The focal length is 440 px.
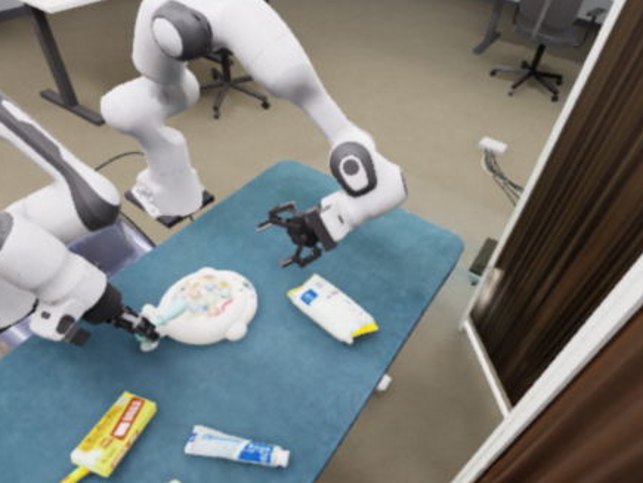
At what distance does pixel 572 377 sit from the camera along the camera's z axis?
53.3cm

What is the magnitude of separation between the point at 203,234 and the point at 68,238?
1.809 ft

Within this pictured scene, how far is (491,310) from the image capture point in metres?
1.662

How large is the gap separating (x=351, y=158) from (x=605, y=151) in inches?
26.88

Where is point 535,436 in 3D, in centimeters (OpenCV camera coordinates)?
(31.6, 28.6, 62.1)

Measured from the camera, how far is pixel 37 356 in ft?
3.281

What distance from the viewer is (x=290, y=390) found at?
3.151ft

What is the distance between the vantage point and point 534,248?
4.477 feet

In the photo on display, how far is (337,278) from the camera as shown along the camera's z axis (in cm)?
119.0

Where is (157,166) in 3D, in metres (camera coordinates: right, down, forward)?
(-0.433, -0.201, 1.204)

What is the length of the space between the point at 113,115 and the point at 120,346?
1.720 feet

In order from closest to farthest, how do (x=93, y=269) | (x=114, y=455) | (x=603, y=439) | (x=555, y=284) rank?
(x=603, y=439)
(x=93, y=269)
(x=114, y=455)
(x=555, y=284)

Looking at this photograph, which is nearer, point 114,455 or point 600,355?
point 600,355

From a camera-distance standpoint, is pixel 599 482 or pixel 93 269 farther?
pixel 93 269

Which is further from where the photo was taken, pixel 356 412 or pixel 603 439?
pixel 356 412

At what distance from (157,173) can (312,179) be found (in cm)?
49.5

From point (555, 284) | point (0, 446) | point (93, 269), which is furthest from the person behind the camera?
point (555, 284)

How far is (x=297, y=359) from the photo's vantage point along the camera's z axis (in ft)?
3.326

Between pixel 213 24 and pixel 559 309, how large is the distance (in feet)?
3.837

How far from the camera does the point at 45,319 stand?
71.9cm

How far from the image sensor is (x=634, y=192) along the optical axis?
38.23 inches

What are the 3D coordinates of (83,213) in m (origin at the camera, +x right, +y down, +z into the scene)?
(-0.370, -0.044, 0.712)

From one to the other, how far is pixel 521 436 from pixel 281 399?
19.21 inches
